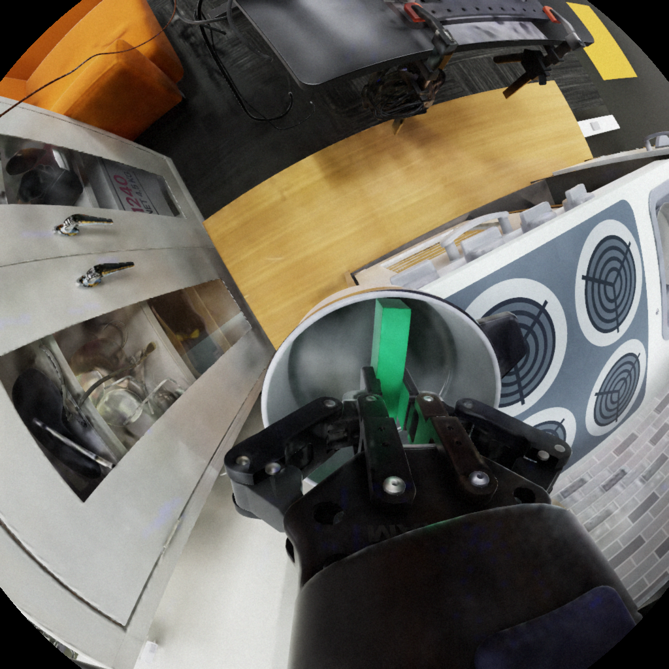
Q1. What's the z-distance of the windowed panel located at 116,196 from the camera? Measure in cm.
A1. Approximately 49.1 centimeters.

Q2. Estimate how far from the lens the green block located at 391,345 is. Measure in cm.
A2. Approximately 14.4 centimeters.

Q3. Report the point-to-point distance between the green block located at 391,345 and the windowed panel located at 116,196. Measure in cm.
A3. Approximately 72.5 centimeters.

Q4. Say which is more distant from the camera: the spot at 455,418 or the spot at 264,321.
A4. The spot at 264,321.

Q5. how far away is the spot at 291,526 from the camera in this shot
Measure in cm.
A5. Approximately 6.2 centimeters.

